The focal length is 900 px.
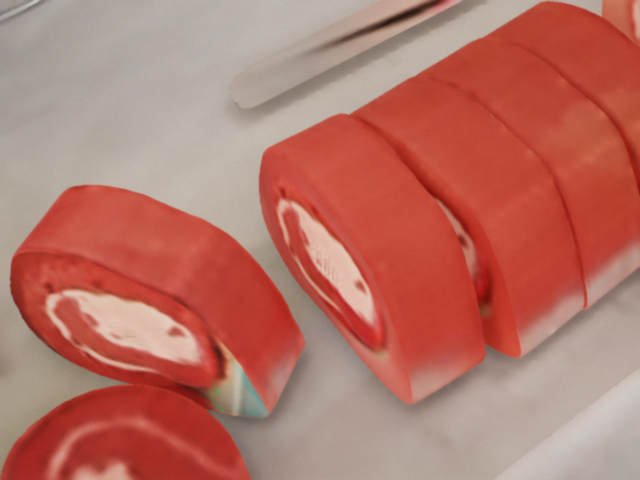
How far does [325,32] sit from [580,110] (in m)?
0.160

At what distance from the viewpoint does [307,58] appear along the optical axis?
40.2cm

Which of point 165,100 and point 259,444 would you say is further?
point 165,100

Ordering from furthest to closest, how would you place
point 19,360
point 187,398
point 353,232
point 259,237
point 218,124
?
point 218,124
point 259,237
point 19,360
point 187,398
point 353,232

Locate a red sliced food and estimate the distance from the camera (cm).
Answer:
[546, 24], 30.9 cm

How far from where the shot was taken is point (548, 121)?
0.283 m

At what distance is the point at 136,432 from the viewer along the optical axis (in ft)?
0.913

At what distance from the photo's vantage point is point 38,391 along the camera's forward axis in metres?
0.312

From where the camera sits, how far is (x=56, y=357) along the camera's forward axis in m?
0.321

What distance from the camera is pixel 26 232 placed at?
0.362 metres

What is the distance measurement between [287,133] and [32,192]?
0.110 meters

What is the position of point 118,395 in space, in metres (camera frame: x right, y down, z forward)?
(-0.064, 0.050, 0.287)

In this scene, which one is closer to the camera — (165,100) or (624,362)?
(624,362)

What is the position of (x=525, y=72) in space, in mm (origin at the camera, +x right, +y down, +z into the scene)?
(67, -54, 293)

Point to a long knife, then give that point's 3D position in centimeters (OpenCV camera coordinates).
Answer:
(305,56), at (-0.6, -8.2, 40.3)

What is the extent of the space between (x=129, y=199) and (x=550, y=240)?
0.422ft

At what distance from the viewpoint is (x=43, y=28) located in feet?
1.487

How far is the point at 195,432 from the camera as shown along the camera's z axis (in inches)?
10.89

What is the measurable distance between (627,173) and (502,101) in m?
0.046
